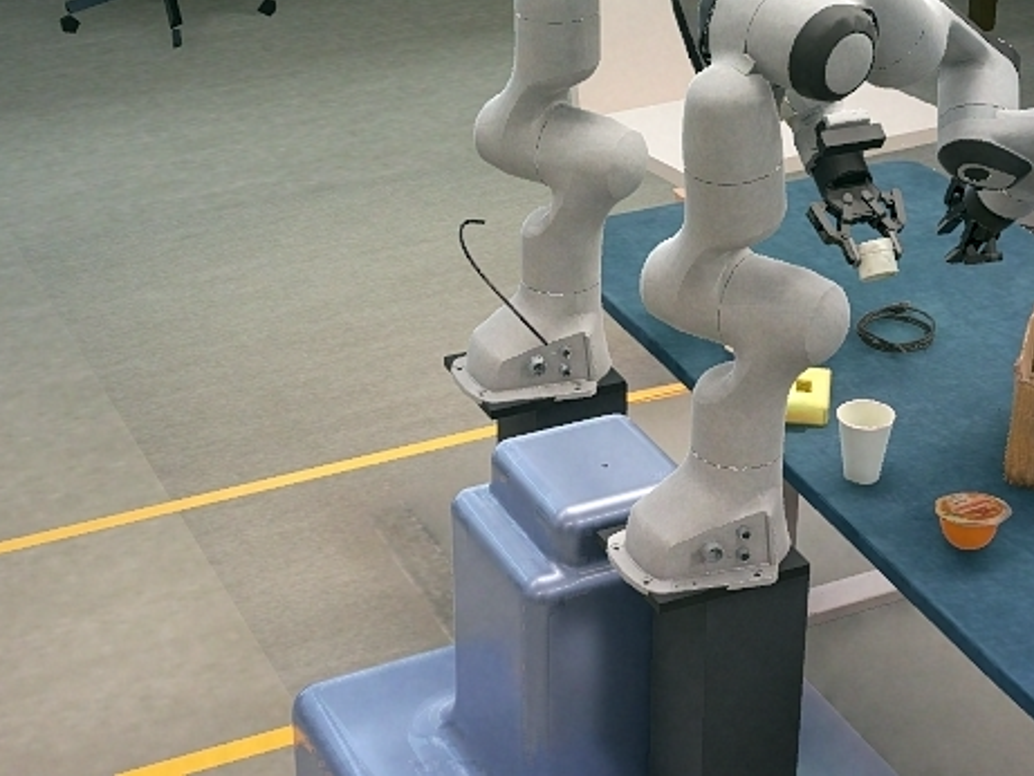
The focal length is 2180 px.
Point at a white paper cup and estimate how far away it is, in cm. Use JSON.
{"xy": [873, 418], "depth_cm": 280.4}
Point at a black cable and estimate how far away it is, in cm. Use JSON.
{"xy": [914, 344], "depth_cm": 310.2}
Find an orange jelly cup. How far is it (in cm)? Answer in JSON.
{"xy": [965, 521], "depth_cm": 261.0}
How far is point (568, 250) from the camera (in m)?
2.915
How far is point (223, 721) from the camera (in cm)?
358.4
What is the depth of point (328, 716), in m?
3.093
